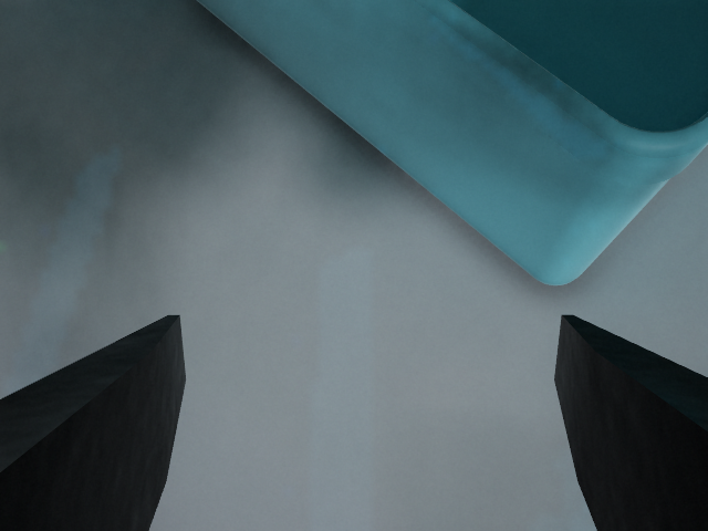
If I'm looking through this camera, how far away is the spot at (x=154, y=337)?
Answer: ~97 mm.
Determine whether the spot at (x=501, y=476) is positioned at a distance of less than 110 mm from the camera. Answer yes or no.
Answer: No.
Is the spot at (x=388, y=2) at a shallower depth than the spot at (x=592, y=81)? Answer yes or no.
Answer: Yes.
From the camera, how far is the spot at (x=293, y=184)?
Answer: ~255 mm.
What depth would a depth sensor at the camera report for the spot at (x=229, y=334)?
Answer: ~239 mm.
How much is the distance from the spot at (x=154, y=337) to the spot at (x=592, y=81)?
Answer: ~202 mm.
